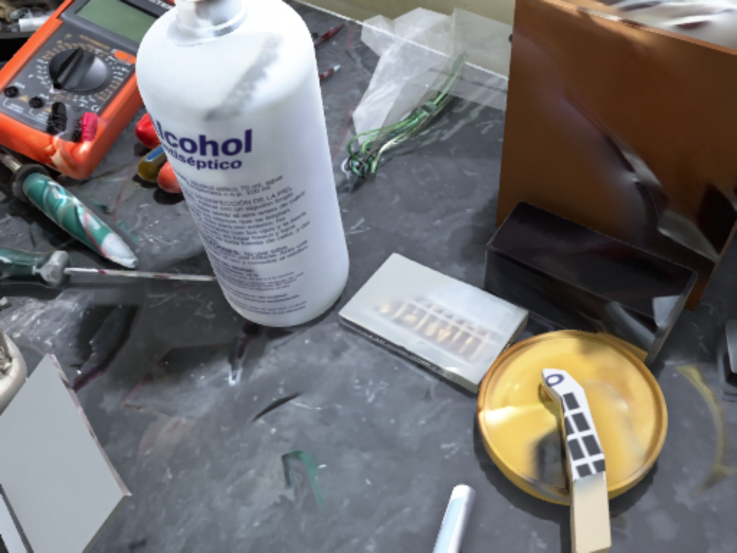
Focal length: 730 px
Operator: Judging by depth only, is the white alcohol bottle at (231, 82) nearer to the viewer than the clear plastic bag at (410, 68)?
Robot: Yep.
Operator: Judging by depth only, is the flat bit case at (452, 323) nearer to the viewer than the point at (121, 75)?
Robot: Yep.
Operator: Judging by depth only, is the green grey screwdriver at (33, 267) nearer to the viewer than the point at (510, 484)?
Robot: Nope.
